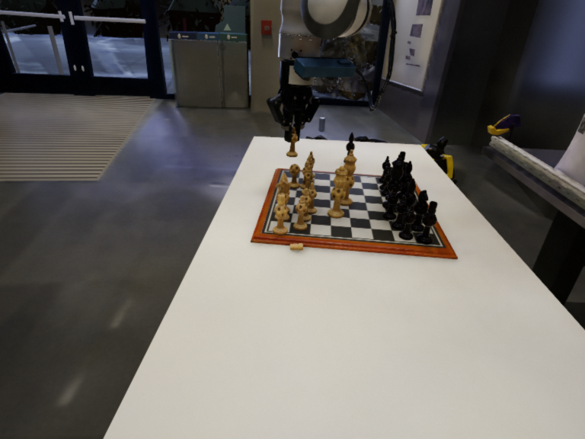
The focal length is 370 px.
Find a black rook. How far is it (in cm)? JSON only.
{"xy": [423, 238], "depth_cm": 68.3}
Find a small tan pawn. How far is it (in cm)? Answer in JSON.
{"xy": [297, 226], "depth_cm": 70.4}
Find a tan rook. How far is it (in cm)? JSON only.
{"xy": [282, 209], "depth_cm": 66.7}
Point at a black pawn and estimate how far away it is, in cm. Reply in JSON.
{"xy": [388, 216], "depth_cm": 76.1}
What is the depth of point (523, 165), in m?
0.837
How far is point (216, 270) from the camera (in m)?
0.605
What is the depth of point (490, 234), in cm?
75.3
